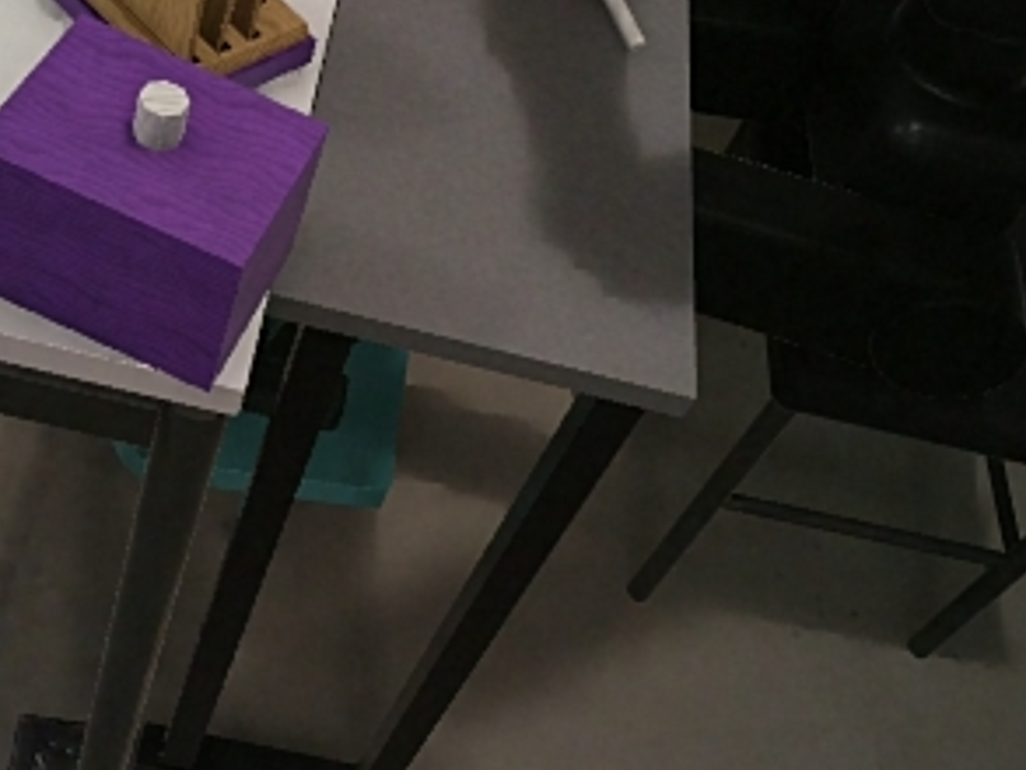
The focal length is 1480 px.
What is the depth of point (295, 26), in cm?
90.0
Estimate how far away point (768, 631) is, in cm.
165.6
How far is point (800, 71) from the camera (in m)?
1.453
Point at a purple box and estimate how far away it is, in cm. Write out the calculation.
Location: (71, 197)
Edge pixels: (69, 328), (191, 63)
Size in pixels = √((191 - 69)² + (328 - 63)²) = 292 px
Real size ≈ 14.7 cm
Distance from the camera = focal length × real size / size in pixels = 1480 × 14.7 / 292 = 74.5 cm
